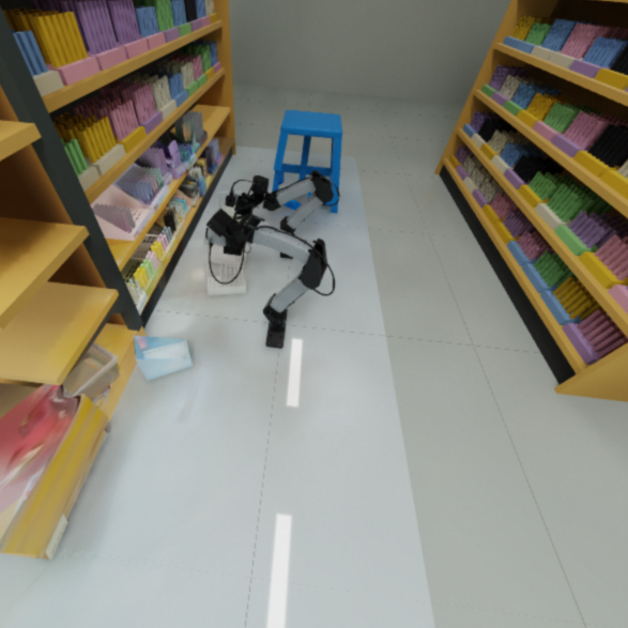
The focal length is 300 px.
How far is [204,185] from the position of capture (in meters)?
1.595

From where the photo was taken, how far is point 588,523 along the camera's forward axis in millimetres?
968

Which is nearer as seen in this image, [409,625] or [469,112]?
[409,625]

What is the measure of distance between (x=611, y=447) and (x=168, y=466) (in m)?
1.414

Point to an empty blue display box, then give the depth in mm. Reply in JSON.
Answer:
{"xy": [163, 356], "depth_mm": 1010}

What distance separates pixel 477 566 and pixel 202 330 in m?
1.085

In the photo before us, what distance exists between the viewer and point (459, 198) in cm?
209.9

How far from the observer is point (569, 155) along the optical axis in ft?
4.382

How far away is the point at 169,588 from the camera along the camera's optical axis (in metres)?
0.685

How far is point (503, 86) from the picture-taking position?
183.0 centimetres

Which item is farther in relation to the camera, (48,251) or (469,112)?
(469,112)

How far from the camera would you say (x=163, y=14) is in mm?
1069

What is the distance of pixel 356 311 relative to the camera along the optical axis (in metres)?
1.357

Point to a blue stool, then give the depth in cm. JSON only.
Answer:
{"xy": [333, 124], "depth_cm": 162.9}

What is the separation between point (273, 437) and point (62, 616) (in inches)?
24.08

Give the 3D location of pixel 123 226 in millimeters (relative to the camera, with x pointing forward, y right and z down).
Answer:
(938, -664, -303)

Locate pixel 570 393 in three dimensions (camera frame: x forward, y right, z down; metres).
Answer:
(1.237, 0.908, 0.283)

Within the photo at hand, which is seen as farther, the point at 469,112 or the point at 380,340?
the point at 469,112

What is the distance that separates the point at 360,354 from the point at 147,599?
0.927m
